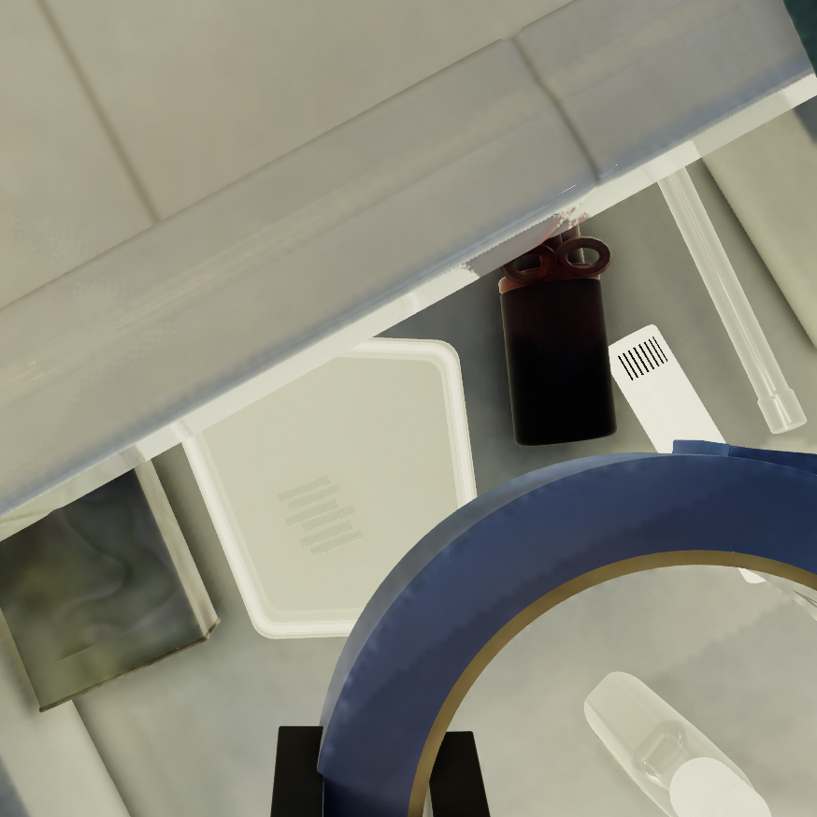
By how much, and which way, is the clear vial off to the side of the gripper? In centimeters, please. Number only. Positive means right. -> 17.1
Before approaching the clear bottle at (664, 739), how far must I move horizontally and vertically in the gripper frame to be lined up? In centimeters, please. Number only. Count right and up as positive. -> [10.2, -10.5]
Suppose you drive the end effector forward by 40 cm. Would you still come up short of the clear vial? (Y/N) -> N
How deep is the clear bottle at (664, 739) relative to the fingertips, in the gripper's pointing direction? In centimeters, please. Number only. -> 13.3
